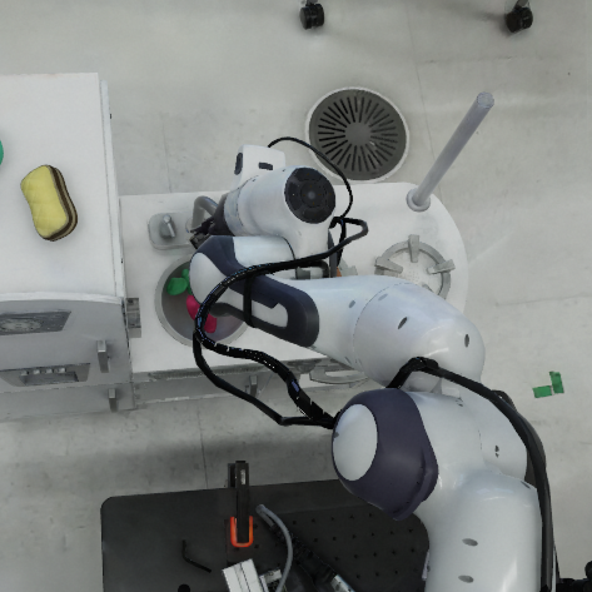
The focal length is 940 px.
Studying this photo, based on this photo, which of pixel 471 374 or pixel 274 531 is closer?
pixel 471 374

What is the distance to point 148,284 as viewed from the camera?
5.061 ft

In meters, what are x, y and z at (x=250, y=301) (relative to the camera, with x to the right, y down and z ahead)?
(-0.051, 0.006, 1.062)

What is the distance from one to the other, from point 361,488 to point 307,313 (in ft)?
0.751

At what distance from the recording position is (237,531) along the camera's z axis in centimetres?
117.1

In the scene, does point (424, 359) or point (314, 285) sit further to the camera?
point (314, 285)

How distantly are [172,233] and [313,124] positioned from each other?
0.754 meters

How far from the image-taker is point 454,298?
1.611 m

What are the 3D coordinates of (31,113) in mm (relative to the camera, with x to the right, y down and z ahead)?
(-329, -228, 1191)

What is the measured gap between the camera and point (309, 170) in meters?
1.146

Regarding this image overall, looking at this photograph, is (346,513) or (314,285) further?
(346,513)

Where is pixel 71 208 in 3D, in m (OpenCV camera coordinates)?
(-0.265, -0.103, 1.124)

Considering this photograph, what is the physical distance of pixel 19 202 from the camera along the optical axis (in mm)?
1155

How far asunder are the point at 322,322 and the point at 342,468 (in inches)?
7.72

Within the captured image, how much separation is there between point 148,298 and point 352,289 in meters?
0.629

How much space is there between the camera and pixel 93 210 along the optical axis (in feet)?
3.825

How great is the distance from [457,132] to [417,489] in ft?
2.422

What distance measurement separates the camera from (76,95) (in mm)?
1206

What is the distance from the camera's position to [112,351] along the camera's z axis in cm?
135.0

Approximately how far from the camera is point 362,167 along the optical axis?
7.047ft

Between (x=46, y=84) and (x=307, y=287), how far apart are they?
458 millimetres

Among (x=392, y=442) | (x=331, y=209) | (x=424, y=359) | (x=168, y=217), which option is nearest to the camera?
(x=392, y=442)

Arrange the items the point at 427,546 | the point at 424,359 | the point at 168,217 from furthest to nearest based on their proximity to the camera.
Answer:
the point at 168,217
the point at 427,546
the point at 424,359
